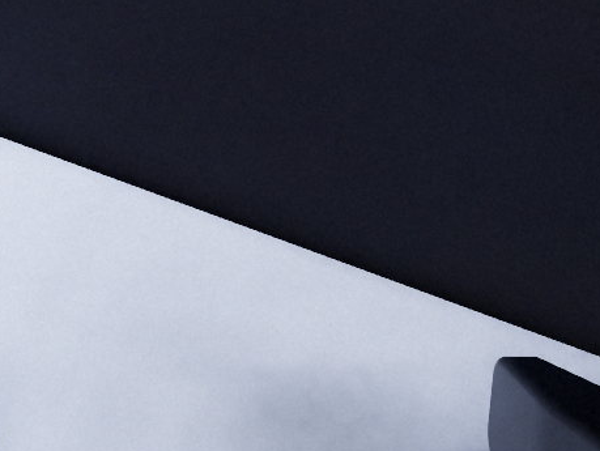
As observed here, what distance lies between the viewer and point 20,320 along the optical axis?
12.7 cm

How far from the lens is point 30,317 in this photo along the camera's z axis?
0.128 metres

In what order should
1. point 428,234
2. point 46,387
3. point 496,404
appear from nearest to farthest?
point 496,404 < point 46,387 < point 428,234

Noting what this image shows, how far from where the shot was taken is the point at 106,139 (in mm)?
150

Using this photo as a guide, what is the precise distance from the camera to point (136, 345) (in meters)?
0.126

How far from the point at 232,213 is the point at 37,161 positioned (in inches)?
1.37

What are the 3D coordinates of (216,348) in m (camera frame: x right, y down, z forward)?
(-0.013, 0.019, 0.126)

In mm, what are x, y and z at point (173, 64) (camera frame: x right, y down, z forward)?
(-25, -31, 158)

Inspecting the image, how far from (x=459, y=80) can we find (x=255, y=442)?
0.080 m

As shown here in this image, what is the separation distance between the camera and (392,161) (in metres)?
0.150

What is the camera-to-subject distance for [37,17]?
0.534 feet

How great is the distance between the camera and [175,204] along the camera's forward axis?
0.137 meters

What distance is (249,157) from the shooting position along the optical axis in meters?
0.150

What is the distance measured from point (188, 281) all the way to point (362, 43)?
0.062 meters

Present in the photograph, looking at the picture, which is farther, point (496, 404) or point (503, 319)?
point (503, 319)

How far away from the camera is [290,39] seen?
0.162 m

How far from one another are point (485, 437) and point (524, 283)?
0.030 meters

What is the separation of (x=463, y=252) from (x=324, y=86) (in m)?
0.042

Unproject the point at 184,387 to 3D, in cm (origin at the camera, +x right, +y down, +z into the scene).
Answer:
(-1.7, 2.4, 12.3)

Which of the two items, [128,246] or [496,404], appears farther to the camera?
[128,246]

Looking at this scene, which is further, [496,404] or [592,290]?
[592,290]

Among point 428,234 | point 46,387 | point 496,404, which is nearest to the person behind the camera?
point 496,404

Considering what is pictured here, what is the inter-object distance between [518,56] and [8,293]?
4.11 inches
